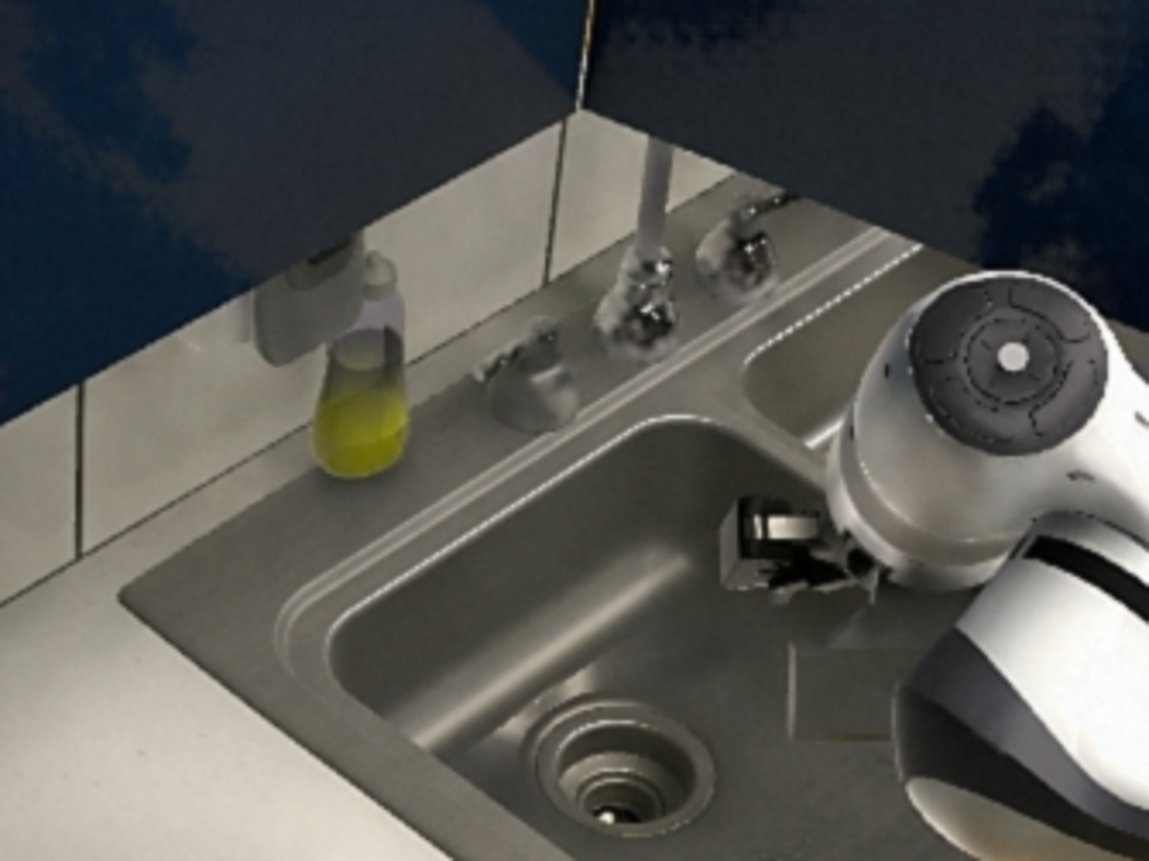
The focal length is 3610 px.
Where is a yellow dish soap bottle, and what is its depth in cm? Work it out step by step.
Location: (354, 385)
Edges: (322, 382), (408, 382)
Size in the image = 408 − 322 = 86 px
True size ≈ 5.2 cm
Distance from the camera = focal length × true size / size in the image = 3610 × 5.2 / 86 = 218.3 cm
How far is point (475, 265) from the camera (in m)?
2.338
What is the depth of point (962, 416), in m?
1.251
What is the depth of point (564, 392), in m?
2.300
